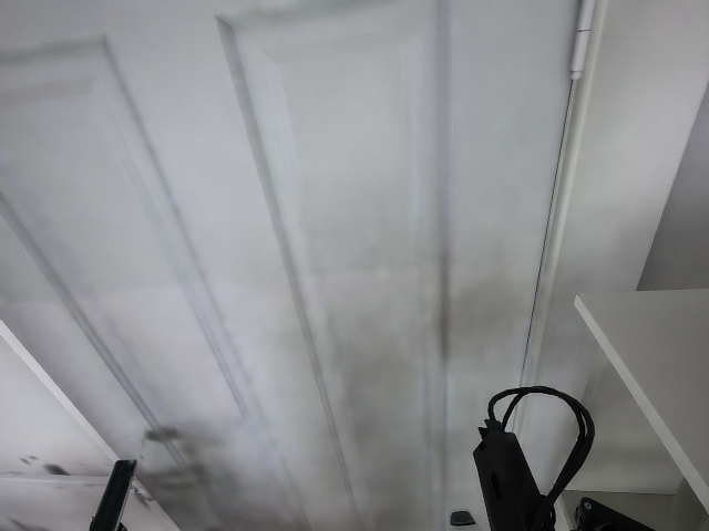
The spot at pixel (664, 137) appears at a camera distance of 358mm.
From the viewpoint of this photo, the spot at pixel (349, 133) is 387mm away.
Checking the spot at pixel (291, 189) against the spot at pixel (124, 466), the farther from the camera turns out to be the spot at pixel (124, 466).
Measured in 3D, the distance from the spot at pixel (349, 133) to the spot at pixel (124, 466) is 665mm.
